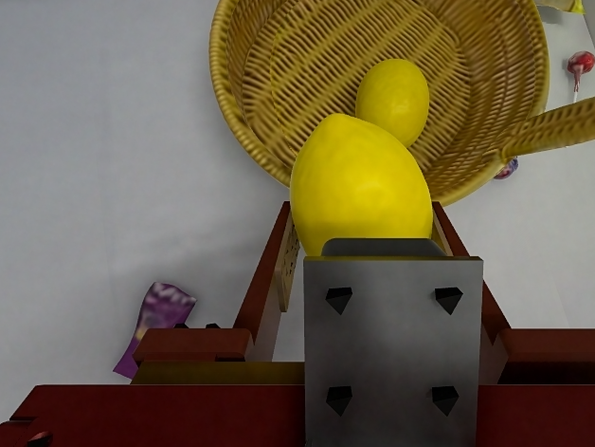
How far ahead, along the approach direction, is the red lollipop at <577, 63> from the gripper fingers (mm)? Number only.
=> 252
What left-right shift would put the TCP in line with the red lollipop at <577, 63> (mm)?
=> right: 251
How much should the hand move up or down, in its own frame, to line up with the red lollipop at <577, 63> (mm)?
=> up: 27
